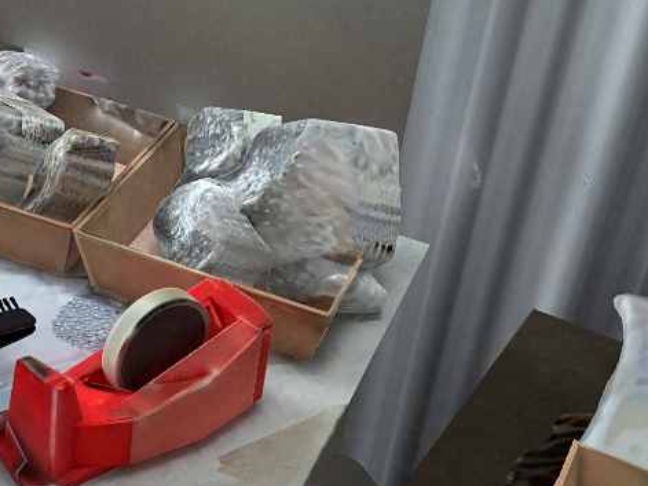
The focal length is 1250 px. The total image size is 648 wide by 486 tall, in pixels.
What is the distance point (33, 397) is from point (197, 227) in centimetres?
27.3

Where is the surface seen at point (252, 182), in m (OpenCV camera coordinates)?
(-0.065, -0.055, 1.141)

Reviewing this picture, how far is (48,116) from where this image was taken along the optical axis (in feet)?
3.781

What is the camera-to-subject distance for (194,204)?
3.691 feet

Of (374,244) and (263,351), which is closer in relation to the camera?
(263,351)

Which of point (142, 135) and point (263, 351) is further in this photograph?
point (142, 135)

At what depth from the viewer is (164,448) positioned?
3.120ft

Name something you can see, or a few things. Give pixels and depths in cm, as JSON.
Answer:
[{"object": "red tape dispenser", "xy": [106, 420], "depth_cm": 90.9}]

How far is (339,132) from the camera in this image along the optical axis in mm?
1112

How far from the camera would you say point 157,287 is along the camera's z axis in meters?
1.096

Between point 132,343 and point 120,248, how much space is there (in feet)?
0.569

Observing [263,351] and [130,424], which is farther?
[263,351]

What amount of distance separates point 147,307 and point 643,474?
1.247 ft

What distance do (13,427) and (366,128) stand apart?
0.414 metres

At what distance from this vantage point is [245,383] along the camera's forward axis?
989mm

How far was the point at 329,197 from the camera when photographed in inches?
44.13

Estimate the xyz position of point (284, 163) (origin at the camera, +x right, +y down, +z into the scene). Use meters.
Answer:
(-0.036, -0.072, 1.124)

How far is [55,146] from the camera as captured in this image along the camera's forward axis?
1.132 meters
